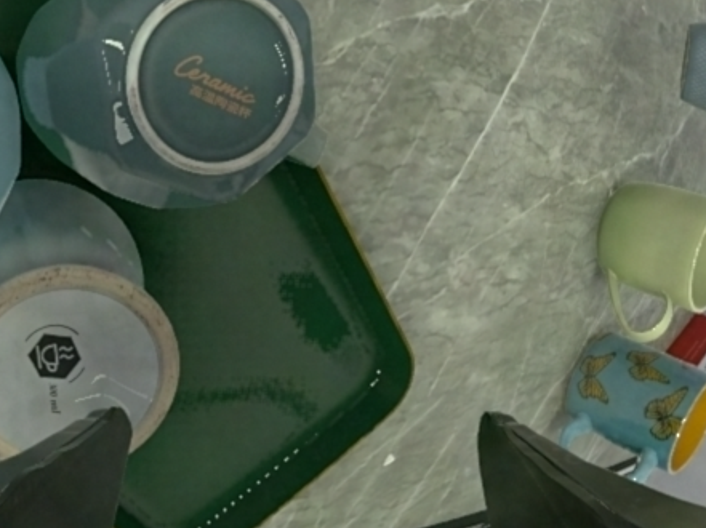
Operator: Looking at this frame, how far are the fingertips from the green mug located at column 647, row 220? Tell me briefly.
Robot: 14.5 inches, roughly.
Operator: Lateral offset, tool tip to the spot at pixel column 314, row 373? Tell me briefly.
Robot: 0.3 inches right, approximately.
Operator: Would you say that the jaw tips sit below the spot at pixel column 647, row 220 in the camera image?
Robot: Yes.
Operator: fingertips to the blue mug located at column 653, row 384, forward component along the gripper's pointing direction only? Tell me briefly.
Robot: About 6.3 inches along the axis.
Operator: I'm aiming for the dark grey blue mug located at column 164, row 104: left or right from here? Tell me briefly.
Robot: Left, that's it.
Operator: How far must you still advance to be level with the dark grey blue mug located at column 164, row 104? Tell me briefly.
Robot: Approx. 2.0 inches.
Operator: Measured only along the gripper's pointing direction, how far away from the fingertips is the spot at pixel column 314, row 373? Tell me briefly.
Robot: The spot at pixel column 314, row 373: 4.9 inches.
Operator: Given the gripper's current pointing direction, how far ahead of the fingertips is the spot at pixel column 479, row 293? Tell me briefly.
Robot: About 7.6 inches, forward only.
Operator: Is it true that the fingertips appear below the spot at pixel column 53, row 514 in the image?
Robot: No.
